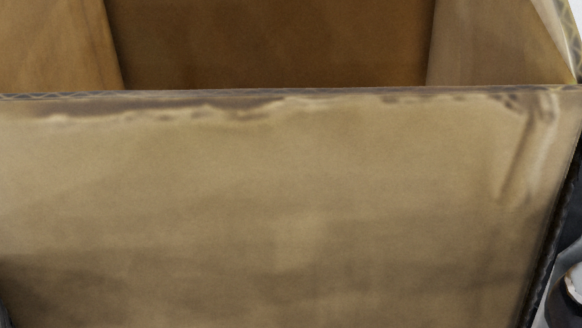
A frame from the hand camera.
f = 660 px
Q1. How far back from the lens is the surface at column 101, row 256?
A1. It's 9.6 centimeters away.

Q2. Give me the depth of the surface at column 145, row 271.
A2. That's 9.8 centimeters.

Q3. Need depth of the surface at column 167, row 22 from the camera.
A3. 15.9 centimeters from the camera.

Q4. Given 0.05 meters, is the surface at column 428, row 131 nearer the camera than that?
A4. No

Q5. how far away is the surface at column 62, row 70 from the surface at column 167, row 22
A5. roughly 3.7 centimeters

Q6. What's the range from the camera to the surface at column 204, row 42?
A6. Close to 16.3 centimeters.

